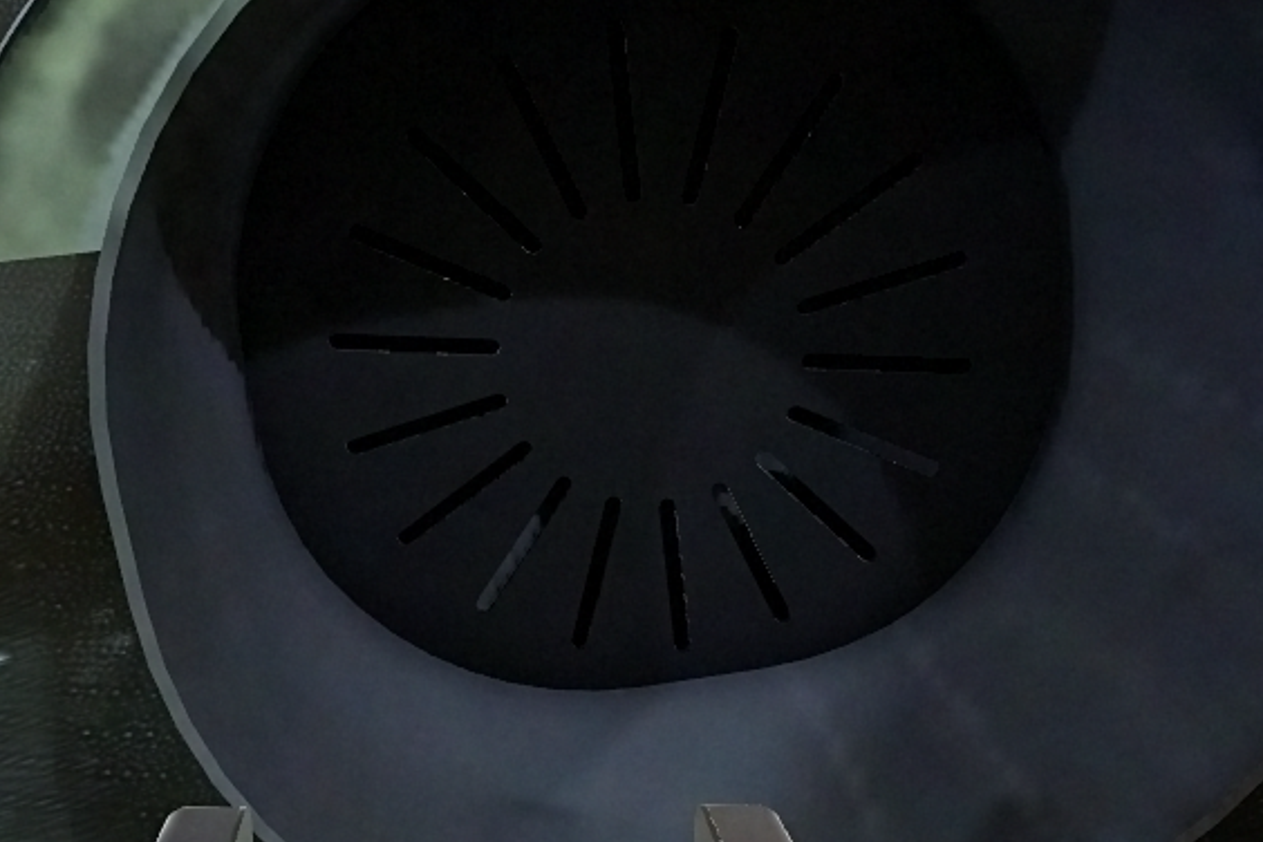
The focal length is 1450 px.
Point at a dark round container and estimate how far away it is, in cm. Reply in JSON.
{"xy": [657, 406], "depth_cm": 34.2}
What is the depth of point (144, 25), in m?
0.20
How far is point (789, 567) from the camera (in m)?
0.35
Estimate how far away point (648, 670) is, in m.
0.36
